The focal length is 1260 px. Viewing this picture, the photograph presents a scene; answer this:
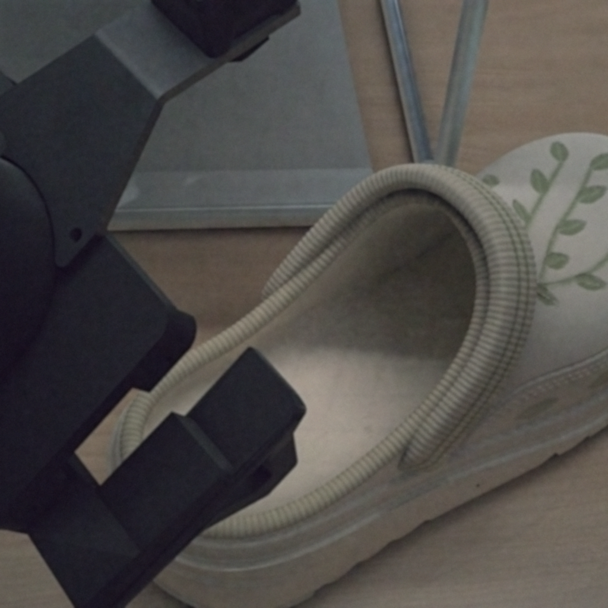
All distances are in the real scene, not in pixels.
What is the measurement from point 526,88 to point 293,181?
0.141 meters

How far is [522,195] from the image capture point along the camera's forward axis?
48.2cm

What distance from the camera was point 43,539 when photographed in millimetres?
278

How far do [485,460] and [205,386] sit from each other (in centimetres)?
10.4

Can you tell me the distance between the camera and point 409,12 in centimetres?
65.2

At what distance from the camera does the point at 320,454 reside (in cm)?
44.1

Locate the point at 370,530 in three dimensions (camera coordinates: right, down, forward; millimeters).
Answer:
(23, 78, 432)

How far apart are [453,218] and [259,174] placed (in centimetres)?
15.5

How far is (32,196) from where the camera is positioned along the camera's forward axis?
27.5cm

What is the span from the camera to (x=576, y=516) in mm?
474

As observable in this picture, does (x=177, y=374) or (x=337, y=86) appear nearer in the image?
(x=177, y=374)

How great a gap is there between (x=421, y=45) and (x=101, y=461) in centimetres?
28.5

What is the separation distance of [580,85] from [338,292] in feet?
0.720

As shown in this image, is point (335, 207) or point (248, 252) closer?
point (335, 207)

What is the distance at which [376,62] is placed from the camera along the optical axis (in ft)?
2.054

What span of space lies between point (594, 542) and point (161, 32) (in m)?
0.278

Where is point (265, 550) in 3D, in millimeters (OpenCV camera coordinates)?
(-13, 80, 407)

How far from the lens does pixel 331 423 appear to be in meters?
0.451

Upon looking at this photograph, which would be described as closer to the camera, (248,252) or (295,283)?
(295,283)

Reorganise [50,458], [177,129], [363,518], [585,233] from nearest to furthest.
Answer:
[50,458] < [363,518] < [585,233] < [177,129]

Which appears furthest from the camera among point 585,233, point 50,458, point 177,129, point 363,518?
point 177,129

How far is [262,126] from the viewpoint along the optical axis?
58.5 cm

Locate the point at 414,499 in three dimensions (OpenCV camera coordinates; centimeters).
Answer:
(3.9, 6.8, 43.8)
